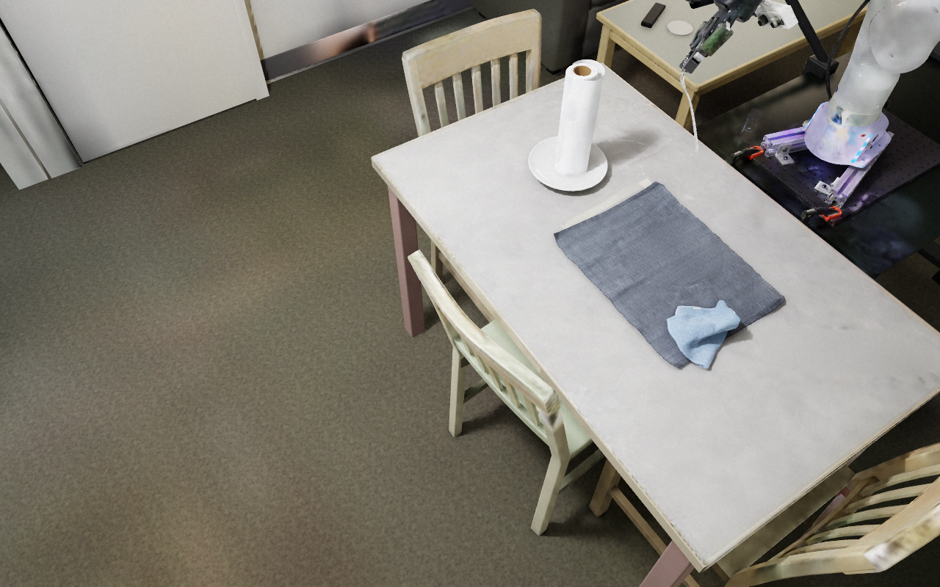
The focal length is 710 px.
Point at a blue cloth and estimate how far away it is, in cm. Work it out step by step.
Location: (701, 329)
Opposite edges: (676, 308), (723, 341)
Size in the image = √((723 − 676)² + (341 − 308)²) = 57 px
Actual size ≈ 11.6 cm
Distance from the camera = focal length × actual size ÷ size in the image = 710 × 11.6 ÷ 57 = 144.5 cm
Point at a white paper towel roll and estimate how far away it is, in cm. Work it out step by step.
Location: (585, 75)
Opposite edges: (567, 176), (587, 59)
Size in the image = √((587 − 567)² + (176 − 59)²) = 119 px
Actual size ≈ 28.4 cm
Distance from the camera = focal length × actual size ÷ size in the image = 710 × 28.4 ÷ 119 = 169.4 cm
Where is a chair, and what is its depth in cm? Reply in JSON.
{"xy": [896, 533], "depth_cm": 111.0}
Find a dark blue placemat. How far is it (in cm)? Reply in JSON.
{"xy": [664, 238], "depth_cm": 164.8}
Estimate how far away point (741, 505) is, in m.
1.269
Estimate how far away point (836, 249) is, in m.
1.680
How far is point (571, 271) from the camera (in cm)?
159.2
